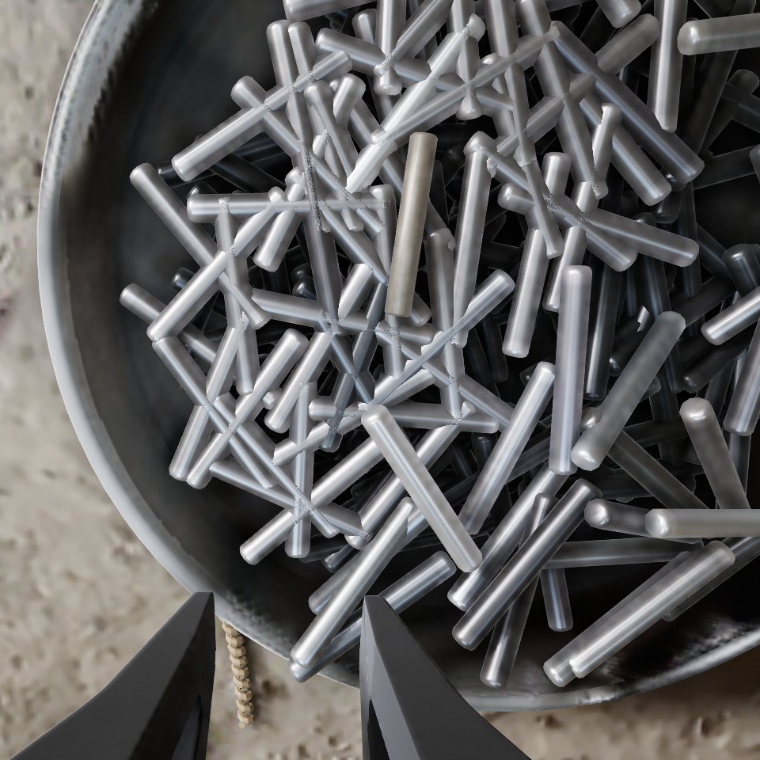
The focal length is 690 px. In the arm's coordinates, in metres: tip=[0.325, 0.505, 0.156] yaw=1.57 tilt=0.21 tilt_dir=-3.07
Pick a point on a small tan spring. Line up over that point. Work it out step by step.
Small tan spring: at (236, 663)
Spot straight below the gripper: (300, 454)
Offset right in the image ≈ -0.020 m
Offset up in the image ≈ -0.082 m
Image right, in the arm's axes = (cos(yaw), sin(yaw)) = (cos(1.57), sin(1.57)) = (0.001, 1.000)
Image up, in the arm's axes = (-sin(yaw), cos(yaw)) = (-1.000, 0.001)
Move = offset right × image right + offset up × image up = -0.020 × (0.001, 1.000) + (-0.082) × (-1.000, 0.001) = (0.082, -0.020) m
Goal = tip + move = (0.325, 0.505) + (0.082, -0.020) = (0.407, 0.485) m
Distance to move = √(0.082² + (-0.020)²) = 0.084 m
Lined up to begin with (within 0.02 m)? 0.084 ≥ 0.02, so no
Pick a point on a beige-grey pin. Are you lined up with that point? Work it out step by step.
Beige-grey pin: at (412, 198)
Spot straight below the gripper: (300, 454)
Offset right in the image ≈ 0.026 m
Offset up in the image ≈ 0.070 m
Image right, in the arm's axes = (cos(yaw), sin(yaw)) = (cos(1.57), sin(1.57)) = (0.001, 1.000)
Image up, in the arm's axes = (-sin(yaw), cos(yaw)) = (-1.000, 0.001)
Move = offset right × image right + offset up × image up = 0.026 × (0.001, 1.000) + 0.070 × (-1.000, 0.001) = (-0.070, 0.026) m
Goal = tip + move = (0.325, 0.505) + (-0.070, 0.026) = (0.255, 0.531) m
Distance to move = √((-0.070)² + 0.026²) = 0.075 m
Lined up (within 0.02 m)? 0.075 ≥ 0.02, so no
